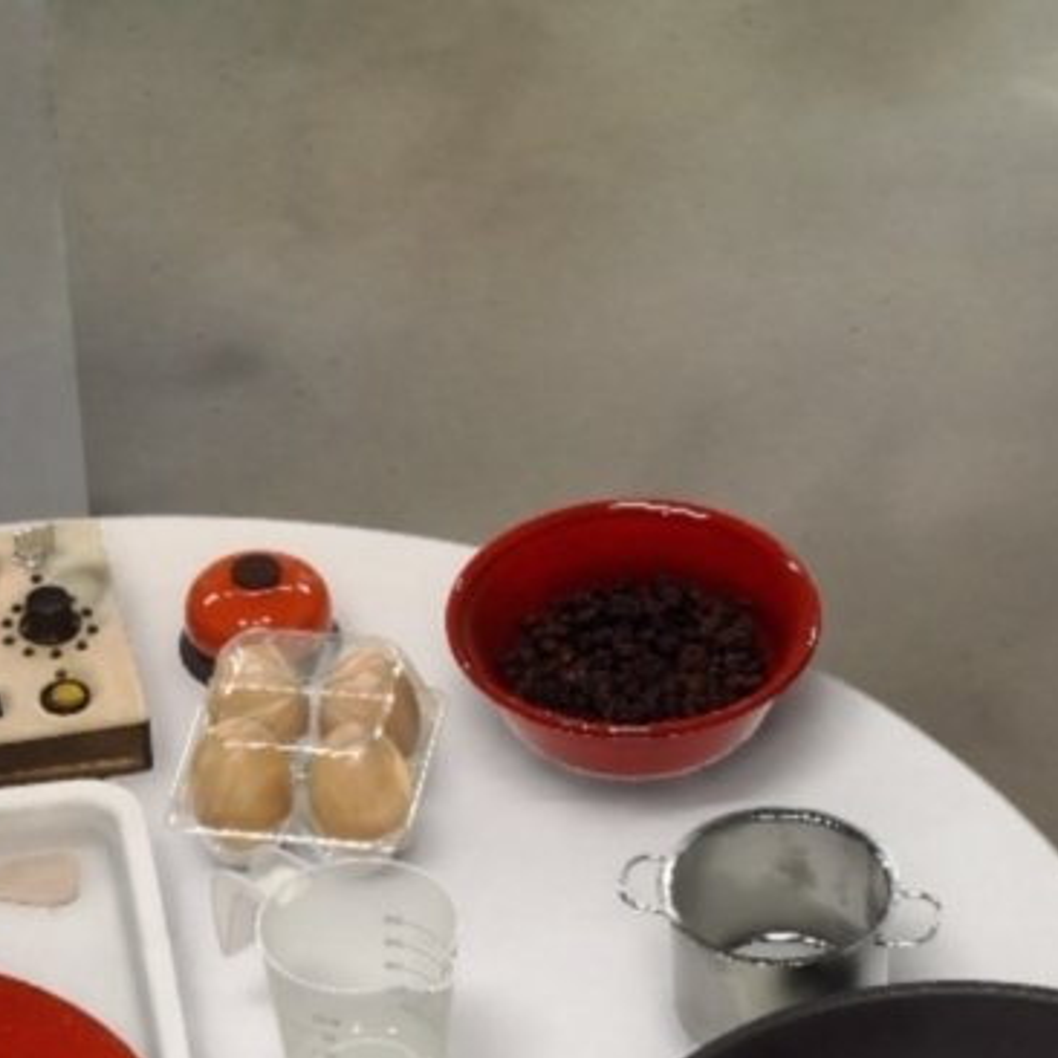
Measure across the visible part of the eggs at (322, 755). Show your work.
Actual size ≈ 10.3 cm
Edge pixels: (193, 719), (427, 785)
Apparent size = √((427 - 193)² + (785 - 719)²) = 243 px
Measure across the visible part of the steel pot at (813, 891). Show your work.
Actual size ≈ 9.9 cm
Edge pixels: (670, 944), (898, 868)
Apparent size = √((898 - 670)² + (944 - 868)²) = 240 px
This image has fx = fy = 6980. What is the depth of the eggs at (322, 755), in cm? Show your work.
Depth = focal length · actual size / apparent size = 6980 · 10.3 / 243 = 295.9 cm
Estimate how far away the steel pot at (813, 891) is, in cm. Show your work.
Depth = focal length · actual size / apparent size = 6980 · 9.9 / 240 = 287.9 cm
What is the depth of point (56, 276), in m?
4.128
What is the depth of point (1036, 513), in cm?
436.0
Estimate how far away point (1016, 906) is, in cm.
296.2
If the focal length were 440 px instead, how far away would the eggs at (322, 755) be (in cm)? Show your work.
Depth = focal length · actual size / apparent size = 440 · 10.3 / 243 = 18.7 cm
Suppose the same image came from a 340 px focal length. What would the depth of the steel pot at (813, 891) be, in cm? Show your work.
Depth = focal length · actual size / apparent size = 340 · 9.9 / 240 = 14.0 cm
